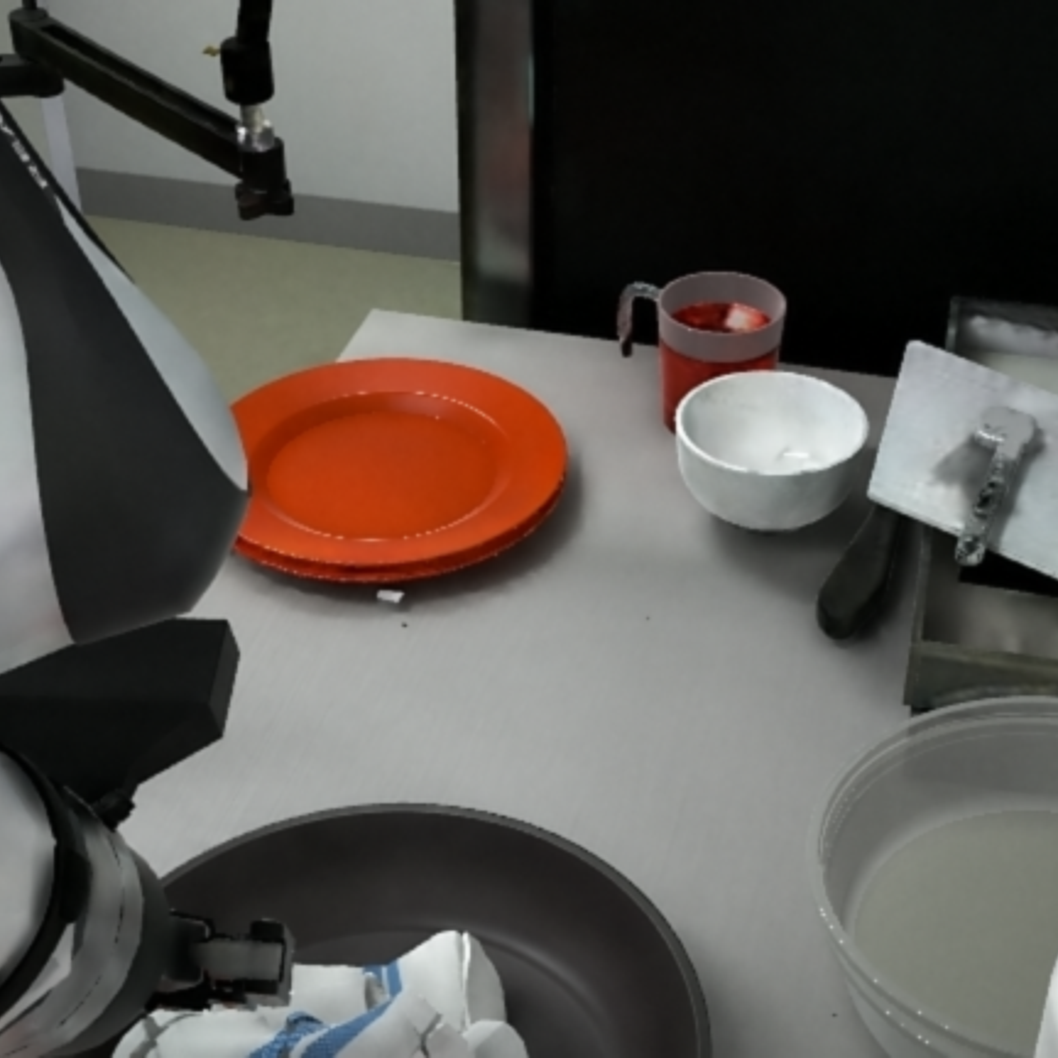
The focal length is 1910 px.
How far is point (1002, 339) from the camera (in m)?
1.395
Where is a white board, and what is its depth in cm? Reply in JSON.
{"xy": [973, 429], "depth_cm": 122.4}
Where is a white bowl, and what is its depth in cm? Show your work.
Location: (789, 461)
Edge pixels: (679, 453), (864, 453)
Apparent span = 864 − 679 = 185 px
Physical span ≈ 12.4 cm
Distance = focal length × physical span / apparent span = 1910 × 12.4 / 185 = 128.0 cm
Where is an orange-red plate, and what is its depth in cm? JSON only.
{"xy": [353, 486], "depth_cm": 133.5}
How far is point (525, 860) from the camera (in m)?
1.005
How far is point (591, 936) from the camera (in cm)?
98.8
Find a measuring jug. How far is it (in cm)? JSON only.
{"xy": [691, 317], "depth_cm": 142.5}
